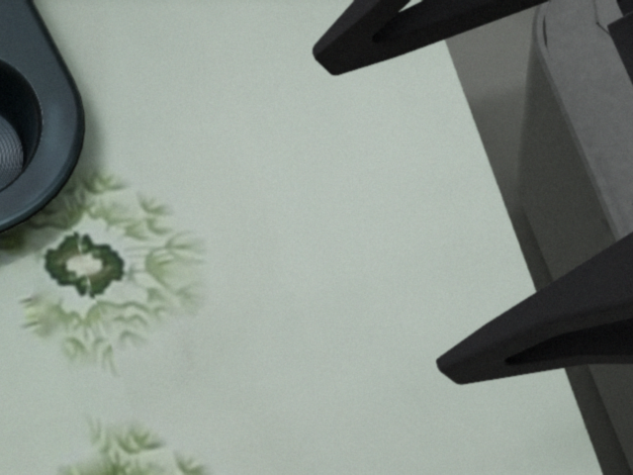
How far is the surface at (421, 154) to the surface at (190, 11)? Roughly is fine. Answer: 11 cm
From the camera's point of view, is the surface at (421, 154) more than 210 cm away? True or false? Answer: false
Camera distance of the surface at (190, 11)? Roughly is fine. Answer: 106 cm
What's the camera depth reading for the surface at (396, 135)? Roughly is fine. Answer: 104 cm
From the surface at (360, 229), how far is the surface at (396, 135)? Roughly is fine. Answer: 4 cm
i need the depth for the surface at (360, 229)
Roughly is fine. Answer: 102 cm
